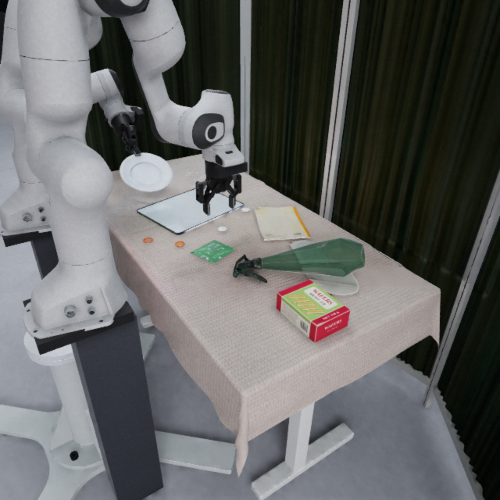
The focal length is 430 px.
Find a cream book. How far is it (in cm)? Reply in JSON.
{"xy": [271, 226], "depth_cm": 135.6}
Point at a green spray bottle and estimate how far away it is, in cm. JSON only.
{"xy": [344, 264], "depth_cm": 107.1}
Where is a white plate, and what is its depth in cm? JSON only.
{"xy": [135, 169], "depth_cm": 153.3}
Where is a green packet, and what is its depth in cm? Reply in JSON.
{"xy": [212, 253], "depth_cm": 121.1}
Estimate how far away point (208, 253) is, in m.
1.211
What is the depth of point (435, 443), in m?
1.523
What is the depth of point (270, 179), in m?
1.947
